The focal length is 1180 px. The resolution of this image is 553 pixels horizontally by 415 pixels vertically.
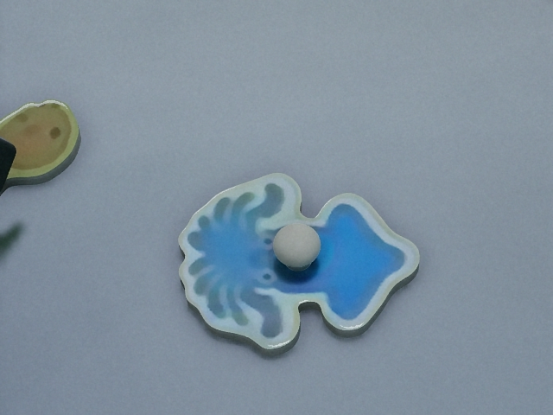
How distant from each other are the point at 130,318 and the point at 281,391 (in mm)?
47

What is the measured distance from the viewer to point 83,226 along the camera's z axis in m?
0.338

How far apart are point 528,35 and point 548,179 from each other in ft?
0.186

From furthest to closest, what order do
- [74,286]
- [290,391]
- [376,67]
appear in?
1. [376,67]
2. [74,286]
3. [290,391]

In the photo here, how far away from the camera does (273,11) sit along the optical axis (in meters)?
0.383

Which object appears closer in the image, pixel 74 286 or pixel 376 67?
pixel 74 286

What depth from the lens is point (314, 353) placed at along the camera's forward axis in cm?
30.9

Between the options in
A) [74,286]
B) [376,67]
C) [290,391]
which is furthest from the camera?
[376,67]

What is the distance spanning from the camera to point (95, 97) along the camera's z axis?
0.366m

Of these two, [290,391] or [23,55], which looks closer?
[290,391]

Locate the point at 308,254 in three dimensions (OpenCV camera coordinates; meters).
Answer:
(0.008, 0.012, 0.311)

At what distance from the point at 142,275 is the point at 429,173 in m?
0.088

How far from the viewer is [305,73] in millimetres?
366

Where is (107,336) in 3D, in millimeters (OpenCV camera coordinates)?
(-45, 35, 316)

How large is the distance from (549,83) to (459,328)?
0.091 meters

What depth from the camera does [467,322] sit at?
0.311 m

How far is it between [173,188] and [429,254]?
7.7 centimetres

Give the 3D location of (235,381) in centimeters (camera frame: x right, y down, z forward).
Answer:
(-1.1, 4.5, 30.6)

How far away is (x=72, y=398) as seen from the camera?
306mm

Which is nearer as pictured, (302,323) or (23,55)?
(302,323)

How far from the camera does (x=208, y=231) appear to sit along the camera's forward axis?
329mm

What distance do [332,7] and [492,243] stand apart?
10.3 cm

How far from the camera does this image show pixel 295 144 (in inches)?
13.78
